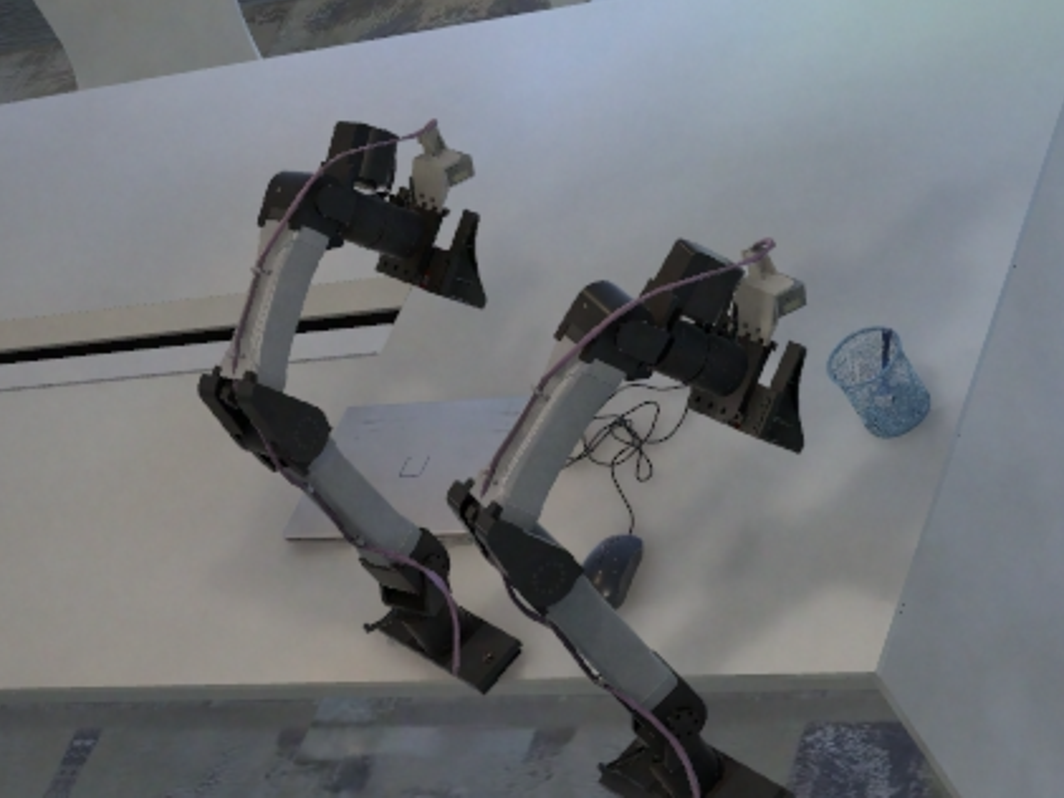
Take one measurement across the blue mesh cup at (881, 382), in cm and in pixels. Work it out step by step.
True size ≈ 12.7 cm
Edge pixels: (849, 334), (912, 429)
Size in the image = √((912 - 849)² + (429 - 334)²) = 114 px
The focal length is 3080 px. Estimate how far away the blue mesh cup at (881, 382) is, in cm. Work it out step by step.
Distance = focal length × true size / size in the image = 3080 × 12.7 / 114 = 343.1 cm
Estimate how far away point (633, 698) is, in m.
3.096
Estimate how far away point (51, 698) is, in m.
5.261
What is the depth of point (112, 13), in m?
5.344
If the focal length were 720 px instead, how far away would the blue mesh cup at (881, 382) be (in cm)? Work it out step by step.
Distance = focal length × true size / size in the image = 720 × 12.7 / 114 = 80.2 cm
